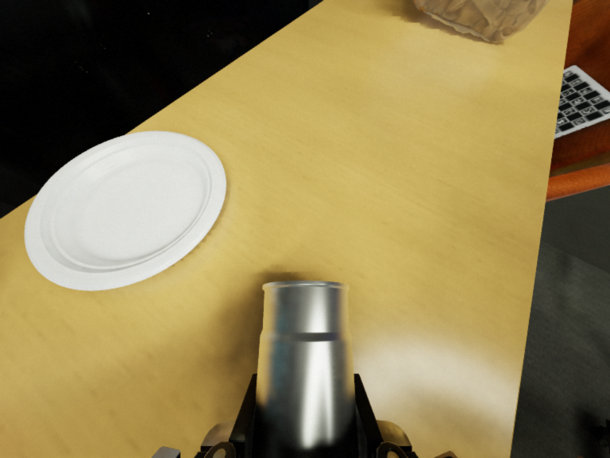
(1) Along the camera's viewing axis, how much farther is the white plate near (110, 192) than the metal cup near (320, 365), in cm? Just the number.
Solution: 10.7
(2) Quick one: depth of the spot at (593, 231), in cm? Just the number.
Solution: 103.4
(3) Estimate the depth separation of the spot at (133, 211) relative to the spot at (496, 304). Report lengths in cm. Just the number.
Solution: 2.5
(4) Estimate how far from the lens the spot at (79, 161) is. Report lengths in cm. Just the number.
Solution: 19.1
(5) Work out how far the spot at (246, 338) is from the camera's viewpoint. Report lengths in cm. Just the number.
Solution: 14.7
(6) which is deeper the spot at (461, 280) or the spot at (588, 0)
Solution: spot at (588, 0)
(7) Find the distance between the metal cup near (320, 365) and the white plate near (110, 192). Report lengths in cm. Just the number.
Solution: 25.7
